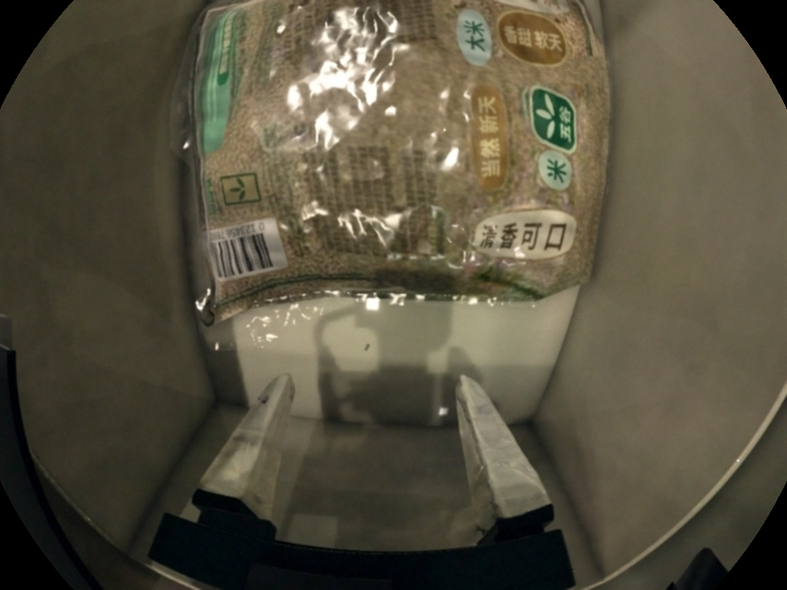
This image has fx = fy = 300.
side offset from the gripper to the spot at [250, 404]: Left 10.5 centimetres
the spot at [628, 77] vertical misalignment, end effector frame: Up 15.8 centimetres
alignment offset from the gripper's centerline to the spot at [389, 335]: Right 0.6 centimetres, down 1.5 centimetres
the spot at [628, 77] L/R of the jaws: Right
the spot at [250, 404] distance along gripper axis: 4.9 centimetres
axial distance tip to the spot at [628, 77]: 6.0 centimetres
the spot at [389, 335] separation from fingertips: 6.1 centimetres
